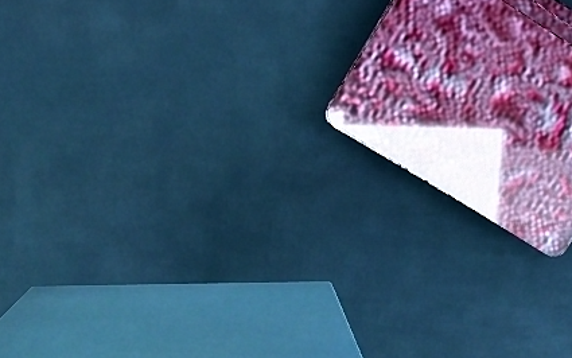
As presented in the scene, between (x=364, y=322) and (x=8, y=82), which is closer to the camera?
(x=8, y=82)

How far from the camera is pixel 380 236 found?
311 mm

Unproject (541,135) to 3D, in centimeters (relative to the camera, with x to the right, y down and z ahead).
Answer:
(7.9, -1.3, 29.4)

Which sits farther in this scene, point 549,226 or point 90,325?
point 549,226

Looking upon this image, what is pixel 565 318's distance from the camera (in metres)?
0.322

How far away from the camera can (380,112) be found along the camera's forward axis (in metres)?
0.288

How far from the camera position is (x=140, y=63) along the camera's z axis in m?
0.295

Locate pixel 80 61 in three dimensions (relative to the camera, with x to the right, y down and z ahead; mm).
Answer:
(-65, -37, 293)

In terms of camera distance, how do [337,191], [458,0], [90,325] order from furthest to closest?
[337,191] → [458,0] → [90,325]

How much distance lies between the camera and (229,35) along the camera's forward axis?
297mm

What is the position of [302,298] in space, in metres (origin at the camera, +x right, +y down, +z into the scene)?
(0.003, 0.025, 0.193)

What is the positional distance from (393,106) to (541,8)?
0.056 metres

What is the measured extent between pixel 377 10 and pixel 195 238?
94 mm

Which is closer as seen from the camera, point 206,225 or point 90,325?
point 90,325

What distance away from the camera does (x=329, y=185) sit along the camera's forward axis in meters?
0.307

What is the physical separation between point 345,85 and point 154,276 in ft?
0.291

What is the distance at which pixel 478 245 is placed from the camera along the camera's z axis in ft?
1.035

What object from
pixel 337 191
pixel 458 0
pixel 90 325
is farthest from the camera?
pixel 337 191

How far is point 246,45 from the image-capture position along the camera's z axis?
11.74 inches

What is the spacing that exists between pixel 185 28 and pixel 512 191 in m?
0.115

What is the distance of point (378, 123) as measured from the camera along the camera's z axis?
288 millimetres

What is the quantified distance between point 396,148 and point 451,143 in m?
0.017
